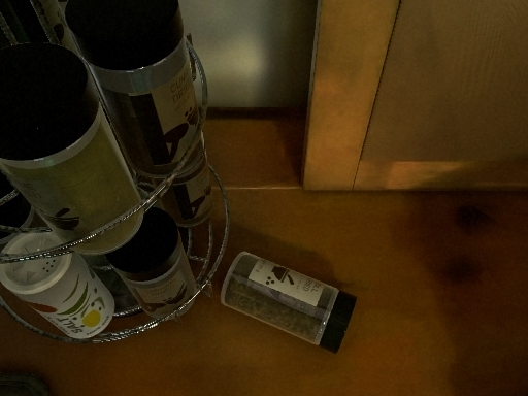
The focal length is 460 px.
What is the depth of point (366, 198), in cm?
41.2
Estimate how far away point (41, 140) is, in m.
0.150
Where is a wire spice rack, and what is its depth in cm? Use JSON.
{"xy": [146, 201], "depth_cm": 20.8}
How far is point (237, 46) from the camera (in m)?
0.404
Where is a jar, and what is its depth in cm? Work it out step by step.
Position in the image: (150, 104)
Endpoints: (110, 122), (196, 102)
Apparent size = √((196 − 110)² + (122 − 102)²) = 88 px
Physical size ≈ 4.1 cm
Depth = focal length × physical size / apparent size = 460 × 4.1 / 88 = 21.4 cm
